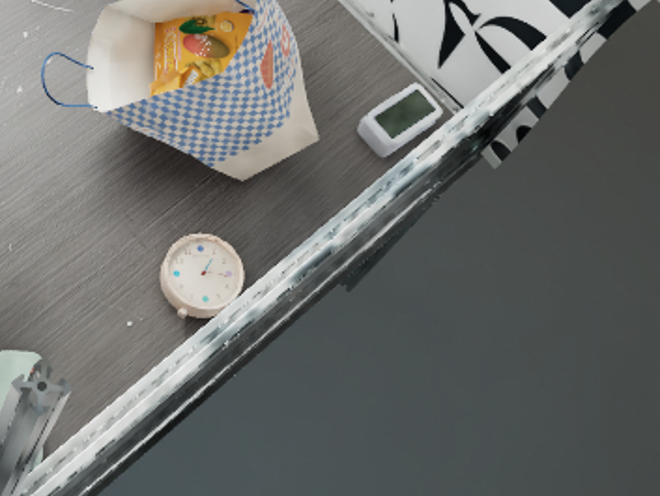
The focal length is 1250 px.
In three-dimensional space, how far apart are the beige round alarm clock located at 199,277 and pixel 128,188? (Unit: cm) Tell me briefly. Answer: Just about 19 cm.
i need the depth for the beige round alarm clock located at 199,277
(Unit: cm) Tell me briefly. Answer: It's about 189 cm away.
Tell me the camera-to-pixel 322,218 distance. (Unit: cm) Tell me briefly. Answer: It's 204 cm away.
